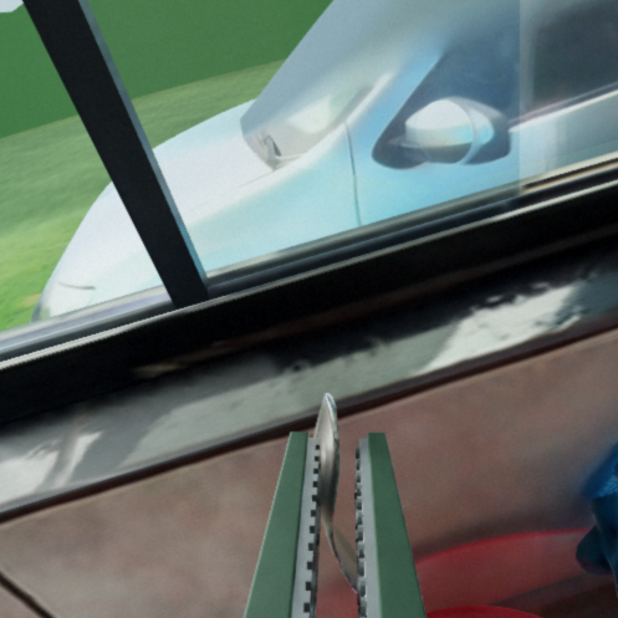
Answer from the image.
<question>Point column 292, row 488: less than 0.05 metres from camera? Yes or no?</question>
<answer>No.</answer>
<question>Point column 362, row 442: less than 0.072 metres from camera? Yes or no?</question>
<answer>No.</answer>
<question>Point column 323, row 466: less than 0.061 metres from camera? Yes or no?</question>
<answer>No.</answer>
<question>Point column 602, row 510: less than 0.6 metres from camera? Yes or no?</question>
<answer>Yes.</answer>
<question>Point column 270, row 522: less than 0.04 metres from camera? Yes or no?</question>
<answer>No.</answer>
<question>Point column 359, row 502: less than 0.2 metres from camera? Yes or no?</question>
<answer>Yes.</answer>
